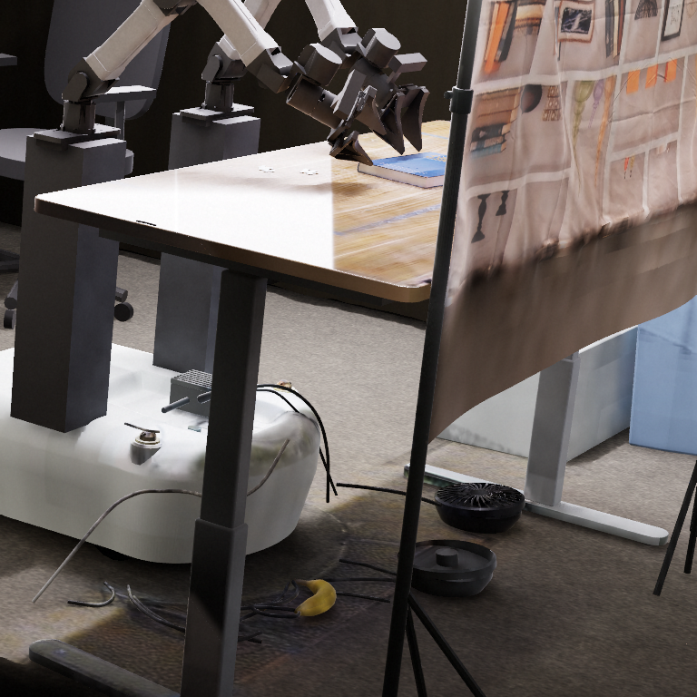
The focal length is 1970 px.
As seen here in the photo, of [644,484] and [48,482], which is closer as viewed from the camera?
[48,482]

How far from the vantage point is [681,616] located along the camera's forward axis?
4112 mm

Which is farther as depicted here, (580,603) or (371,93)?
(580,603)

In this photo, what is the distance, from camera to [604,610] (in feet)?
13.458

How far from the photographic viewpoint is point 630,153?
3.675 metres

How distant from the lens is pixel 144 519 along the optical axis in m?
3.961

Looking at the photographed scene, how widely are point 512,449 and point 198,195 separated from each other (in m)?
1.752

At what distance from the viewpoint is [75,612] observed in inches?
150.39

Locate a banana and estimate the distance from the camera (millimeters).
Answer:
(324, 592), 3937 millimeters

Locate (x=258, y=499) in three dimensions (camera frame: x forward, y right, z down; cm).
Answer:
(402.6, -18.5, 30.9)

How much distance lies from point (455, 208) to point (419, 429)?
1.175 feet

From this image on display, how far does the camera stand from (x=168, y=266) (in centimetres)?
437.2

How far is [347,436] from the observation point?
5.019m

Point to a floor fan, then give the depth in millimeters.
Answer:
(501, 507), 4434 millimeters

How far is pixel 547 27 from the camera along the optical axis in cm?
313.9

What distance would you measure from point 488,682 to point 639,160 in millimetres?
1026

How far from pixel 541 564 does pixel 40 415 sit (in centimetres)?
114.9

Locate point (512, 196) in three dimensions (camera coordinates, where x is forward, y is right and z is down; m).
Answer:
(3.187, 0.265, -0.246)

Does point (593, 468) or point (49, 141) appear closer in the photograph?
point (49, 141)
